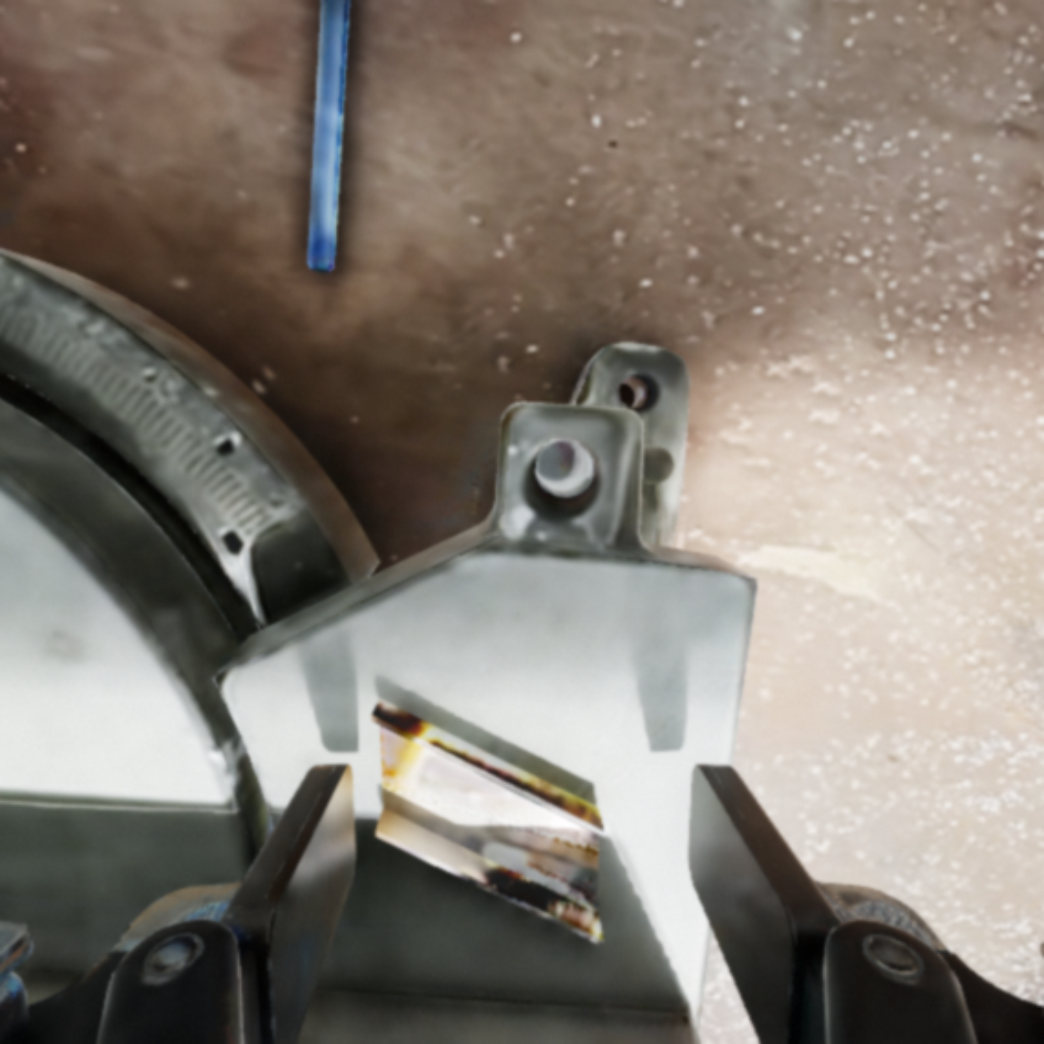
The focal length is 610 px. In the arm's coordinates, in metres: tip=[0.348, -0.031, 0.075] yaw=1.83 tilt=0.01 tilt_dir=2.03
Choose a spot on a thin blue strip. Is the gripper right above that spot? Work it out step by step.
Thin blue strip: at (324, 256)
Going straight down, the gripper lands at: (519, 767)
Error right in the picture ≈ -0.058 m
Error up in the picture ≈ 0.122 m
Picture right, in the arm's axes = (cos(yaw), sin(yaw)) = (cos(1.83), sin(1.83)) = (-0.256, 0.967)
Picture up, in the arm's axes = (-sin(yaw), cos(yaw)) = (-0.967, -0.256)
Move = error right * picture right + error up * picture up = -0.058 * (-0.256, 0.967) + 0.122 * (-0.967, -0.256) = (-0.103, -0.087) m
Goal = tip + move = (0.348, -0.031) + (-0.103, -0.087) = (0.245, -0.118) m
Length of the move = sqrt((-0.103)^2 + (-0.087)^2) = 0.135 m
Lined up (within 0.02 m)? 0.135 >= 0.02, so no
